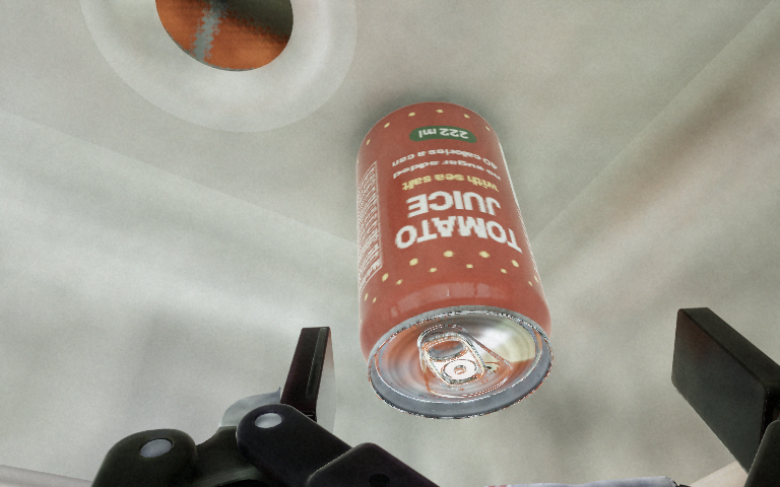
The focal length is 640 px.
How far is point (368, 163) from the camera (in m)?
0.23
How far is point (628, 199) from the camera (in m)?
0.27
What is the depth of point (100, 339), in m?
0.24
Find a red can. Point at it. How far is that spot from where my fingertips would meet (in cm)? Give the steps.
Where the fingertips would meet: pixel (494, 329), depth: about 17.1 cm
Red can: pixel (423, 159), depth: about 20.7 cm
Forward = object depth - fingertip depth = 20.7 - 17.1 = 3.6 cm
Right of the fingertips: about -1.7 cm
Down from the fingertips: about -5.0 cm
Distance = sqrt(forward^2 + right^2 + down^2) = sqrt(3.6^2 + (-1.7)^2 + (-5.0)^2) = 6.4 cm
